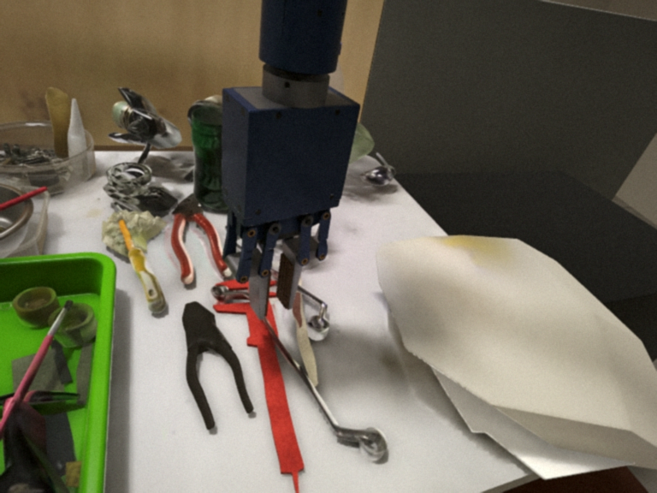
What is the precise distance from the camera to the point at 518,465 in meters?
0.334

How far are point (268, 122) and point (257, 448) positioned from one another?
244 mm

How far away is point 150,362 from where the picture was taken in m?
0.358

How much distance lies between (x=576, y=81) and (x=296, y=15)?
95.6cm

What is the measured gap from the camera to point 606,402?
1.043 feet

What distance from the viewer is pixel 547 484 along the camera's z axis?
2.072 feet

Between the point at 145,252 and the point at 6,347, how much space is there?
0.537 feet

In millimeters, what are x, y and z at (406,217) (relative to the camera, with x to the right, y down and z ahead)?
(123, -45, 630)

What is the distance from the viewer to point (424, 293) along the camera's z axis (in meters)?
0.397

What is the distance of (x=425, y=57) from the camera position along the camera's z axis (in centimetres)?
76.7

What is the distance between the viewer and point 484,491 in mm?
315

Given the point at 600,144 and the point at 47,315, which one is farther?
the point at 600,144

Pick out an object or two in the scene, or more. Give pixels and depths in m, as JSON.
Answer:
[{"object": "silver wrench", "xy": [364, 445], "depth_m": 0.316}, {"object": "cream-white faceted shell", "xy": [563, 341], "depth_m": 0.371}, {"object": "red caliper", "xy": [289, 453], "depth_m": 0.309}, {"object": "reel", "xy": [163, 135], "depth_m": 0.560}, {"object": "pliers", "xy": [209, 333], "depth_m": 0.379}]

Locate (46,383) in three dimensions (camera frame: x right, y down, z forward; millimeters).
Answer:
(-225, 110, 320)

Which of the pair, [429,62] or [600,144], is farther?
[600,144]

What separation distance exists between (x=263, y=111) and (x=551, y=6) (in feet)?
2.724

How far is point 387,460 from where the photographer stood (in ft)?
1.051

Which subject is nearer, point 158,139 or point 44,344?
point 44,344
